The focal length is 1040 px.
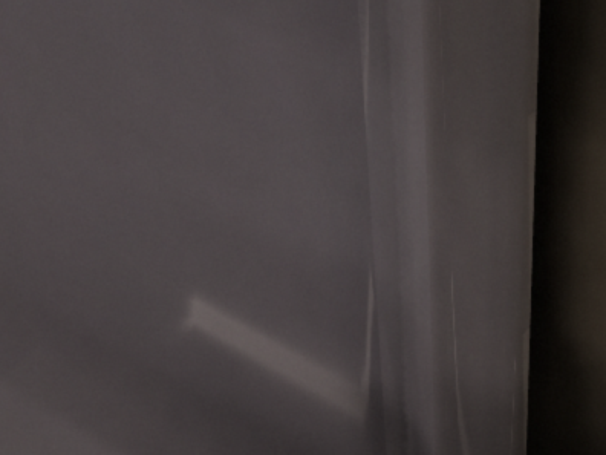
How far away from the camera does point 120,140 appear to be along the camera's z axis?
12.3 centimetres

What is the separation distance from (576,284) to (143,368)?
0.066 meters

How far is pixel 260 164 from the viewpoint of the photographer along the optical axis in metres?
0.112

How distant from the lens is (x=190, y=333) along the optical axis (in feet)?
0.438

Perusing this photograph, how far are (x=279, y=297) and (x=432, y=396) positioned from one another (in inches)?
0.96

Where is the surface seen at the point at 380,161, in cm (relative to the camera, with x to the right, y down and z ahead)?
(0.8, -0.6, 10.2)

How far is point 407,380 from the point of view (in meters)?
0.113

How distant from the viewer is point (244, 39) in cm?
10.5

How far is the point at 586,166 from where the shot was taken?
3.65 inches

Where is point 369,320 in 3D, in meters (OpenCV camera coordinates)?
(0.007, 0.010, 0.115)

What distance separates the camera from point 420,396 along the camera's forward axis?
11.0 centimetres

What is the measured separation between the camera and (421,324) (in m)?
0.103

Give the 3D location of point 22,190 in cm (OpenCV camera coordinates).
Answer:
(-3.5, -0.5, 13.8)

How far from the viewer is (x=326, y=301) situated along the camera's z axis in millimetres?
117

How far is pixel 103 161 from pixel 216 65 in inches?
0.96
